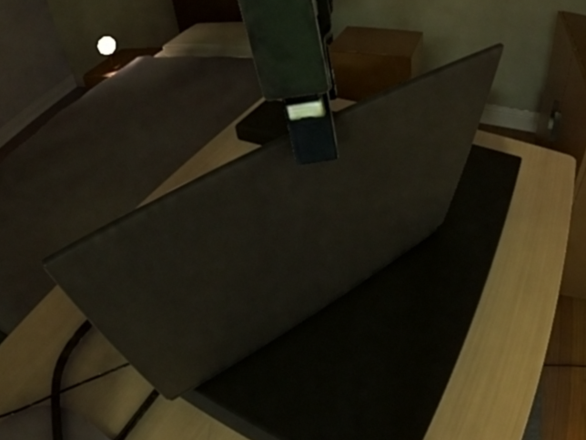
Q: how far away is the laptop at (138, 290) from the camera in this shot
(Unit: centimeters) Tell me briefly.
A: 24 centimetres.
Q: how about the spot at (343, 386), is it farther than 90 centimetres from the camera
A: No
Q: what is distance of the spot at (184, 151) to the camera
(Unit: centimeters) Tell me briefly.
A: Somewhere near 162 centimetres.
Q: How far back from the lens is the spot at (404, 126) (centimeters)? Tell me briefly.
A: Roughly 29 centimetres from the viewpoint.
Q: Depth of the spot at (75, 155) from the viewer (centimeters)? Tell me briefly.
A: Maybe 175 centimetres.
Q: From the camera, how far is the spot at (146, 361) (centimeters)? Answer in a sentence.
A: That's 30 centimetres.
